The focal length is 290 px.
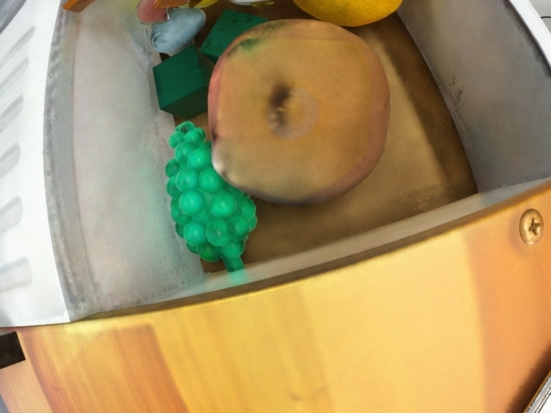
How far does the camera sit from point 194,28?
5.43 inches

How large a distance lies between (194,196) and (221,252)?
0.030 metres

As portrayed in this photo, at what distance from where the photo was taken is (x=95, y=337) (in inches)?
2.06

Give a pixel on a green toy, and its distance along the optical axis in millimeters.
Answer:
[229,211], 118 millimeters

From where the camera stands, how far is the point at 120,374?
0.051 meters

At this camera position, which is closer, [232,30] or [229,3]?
[232,30]

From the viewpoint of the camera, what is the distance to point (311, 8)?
0.109 metres

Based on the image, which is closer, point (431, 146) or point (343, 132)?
point (343, 132)

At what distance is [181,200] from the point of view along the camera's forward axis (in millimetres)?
117

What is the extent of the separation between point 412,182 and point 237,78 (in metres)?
0.094

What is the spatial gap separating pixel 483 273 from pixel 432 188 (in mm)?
97

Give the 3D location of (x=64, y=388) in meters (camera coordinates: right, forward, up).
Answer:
(-0.060, 0.054, -0.052)

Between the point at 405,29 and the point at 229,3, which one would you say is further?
the point at 229,3

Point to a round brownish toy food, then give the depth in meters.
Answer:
(323, 94), 0.085 meters

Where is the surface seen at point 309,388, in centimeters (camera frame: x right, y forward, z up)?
(0.6, 4.4, -3.3)

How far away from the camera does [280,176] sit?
0.093 m

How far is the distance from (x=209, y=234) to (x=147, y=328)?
0.069 meters

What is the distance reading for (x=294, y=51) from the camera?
8.6cm

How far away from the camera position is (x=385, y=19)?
0.440 feet
